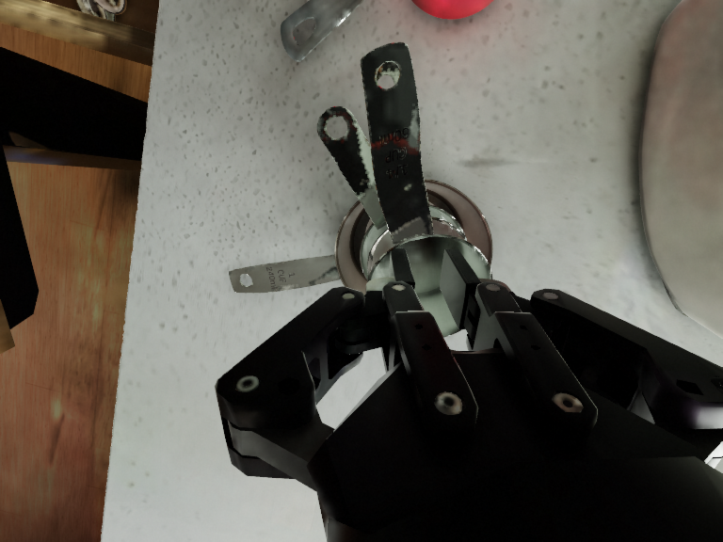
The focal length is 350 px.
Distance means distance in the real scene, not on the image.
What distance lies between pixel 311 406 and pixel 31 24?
468mm

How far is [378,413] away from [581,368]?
0.083 meters

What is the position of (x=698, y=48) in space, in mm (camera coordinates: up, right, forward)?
(107, 162, 168)

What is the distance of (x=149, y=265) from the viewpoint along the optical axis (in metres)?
0.256

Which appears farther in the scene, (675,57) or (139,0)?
(139,0)

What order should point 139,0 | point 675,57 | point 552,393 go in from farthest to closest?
point 139,0
point 675,57
point 552,393

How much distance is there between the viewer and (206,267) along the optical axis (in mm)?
254

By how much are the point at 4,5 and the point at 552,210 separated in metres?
0.445

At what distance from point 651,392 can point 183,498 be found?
36.3cm

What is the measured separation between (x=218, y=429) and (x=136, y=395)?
0.234 ft

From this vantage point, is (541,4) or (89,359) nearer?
(541,4)

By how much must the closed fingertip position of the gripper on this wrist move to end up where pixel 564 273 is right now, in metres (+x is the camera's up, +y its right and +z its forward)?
(-0.003, 0.111, 0.070)

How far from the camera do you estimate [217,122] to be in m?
0.228

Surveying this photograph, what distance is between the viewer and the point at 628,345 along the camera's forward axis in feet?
0.329

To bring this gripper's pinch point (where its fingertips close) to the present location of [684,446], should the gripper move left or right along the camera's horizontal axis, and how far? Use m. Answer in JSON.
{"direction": "right", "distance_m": 0.039}

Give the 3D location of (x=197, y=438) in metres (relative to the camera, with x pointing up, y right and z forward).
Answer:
(-0.141, -0.138, 0.293)

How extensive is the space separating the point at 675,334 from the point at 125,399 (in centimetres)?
42.3

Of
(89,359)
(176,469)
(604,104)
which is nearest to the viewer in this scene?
(604,104)

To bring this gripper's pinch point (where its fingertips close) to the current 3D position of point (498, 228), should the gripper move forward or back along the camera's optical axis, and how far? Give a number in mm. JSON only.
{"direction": "forward", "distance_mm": 65}

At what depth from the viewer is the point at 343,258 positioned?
0.713 feet

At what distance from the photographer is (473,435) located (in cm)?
7.4

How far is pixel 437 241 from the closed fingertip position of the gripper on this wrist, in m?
0.018

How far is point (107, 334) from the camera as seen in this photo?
129.9 centimetres

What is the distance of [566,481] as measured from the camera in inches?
1.59

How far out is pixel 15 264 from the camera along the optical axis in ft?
1.493

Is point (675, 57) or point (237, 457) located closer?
point (237, 457)

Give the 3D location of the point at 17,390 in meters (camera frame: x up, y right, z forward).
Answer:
(-0.474, -1.360, 1.383)
